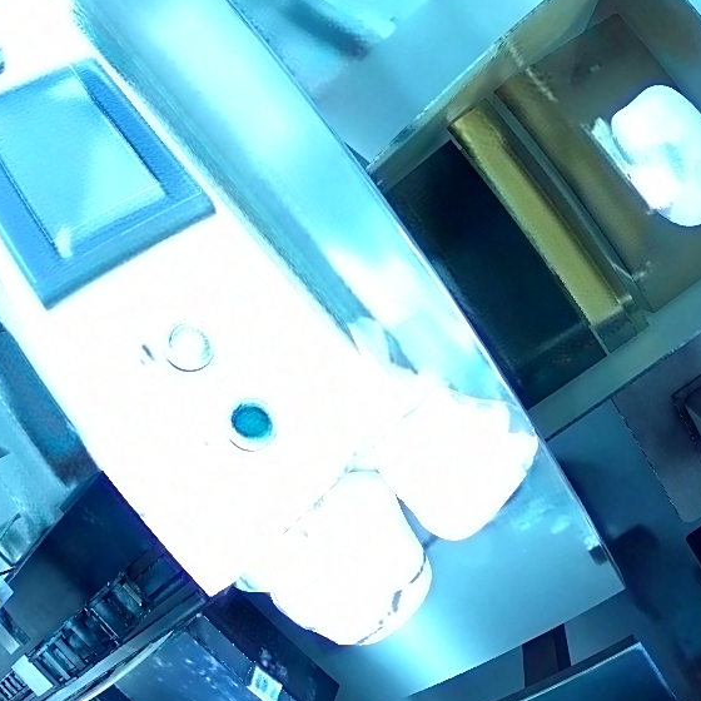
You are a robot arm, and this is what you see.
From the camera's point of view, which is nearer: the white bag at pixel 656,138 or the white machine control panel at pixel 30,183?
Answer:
the white machine control panel
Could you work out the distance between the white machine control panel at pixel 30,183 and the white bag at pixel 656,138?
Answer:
roughly 750 mm
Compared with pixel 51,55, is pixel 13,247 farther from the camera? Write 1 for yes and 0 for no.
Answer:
0
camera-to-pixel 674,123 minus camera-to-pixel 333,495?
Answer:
roughly 157 mm
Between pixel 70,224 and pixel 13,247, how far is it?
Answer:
roughly 46 mm
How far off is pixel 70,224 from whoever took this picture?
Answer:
roughly 364 mm
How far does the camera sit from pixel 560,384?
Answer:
roughly 734 mm
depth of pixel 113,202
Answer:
roughly 384 mm
